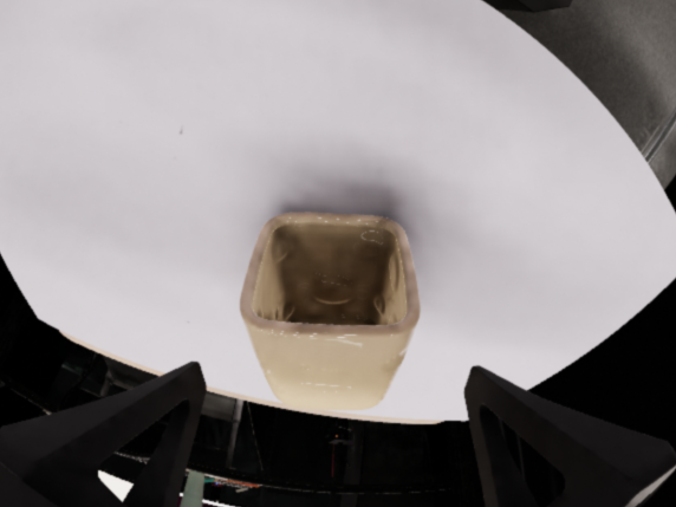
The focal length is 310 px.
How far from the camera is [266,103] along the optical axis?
0.137 metres

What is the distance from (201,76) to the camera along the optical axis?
12.4cm

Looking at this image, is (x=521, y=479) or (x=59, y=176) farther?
(x=59, y=176)

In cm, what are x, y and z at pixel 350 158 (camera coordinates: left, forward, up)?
(-0.7, 15.9, 5.0)

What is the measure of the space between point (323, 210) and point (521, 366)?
1.155 feet

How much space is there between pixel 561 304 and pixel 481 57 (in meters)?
0.252

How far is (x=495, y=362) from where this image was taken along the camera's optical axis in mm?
330

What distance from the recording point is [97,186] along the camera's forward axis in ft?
0.544

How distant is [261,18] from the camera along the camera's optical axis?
4.18 inches

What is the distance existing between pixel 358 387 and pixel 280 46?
175 millimetres

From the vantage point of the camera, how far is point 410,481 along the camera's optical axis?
125.2cm

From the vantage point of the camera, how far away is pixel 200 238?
0.653 feet

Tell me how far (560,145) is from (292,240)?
6.98 inches

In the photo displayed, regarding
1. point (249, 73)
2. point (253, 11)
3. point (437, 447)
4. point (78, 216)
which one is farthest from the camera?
point (437, 447)

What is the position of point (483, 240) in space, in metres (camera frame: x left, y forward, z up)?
(-0.101, 0.197, 0.009)

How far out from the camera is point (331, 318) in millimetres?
249
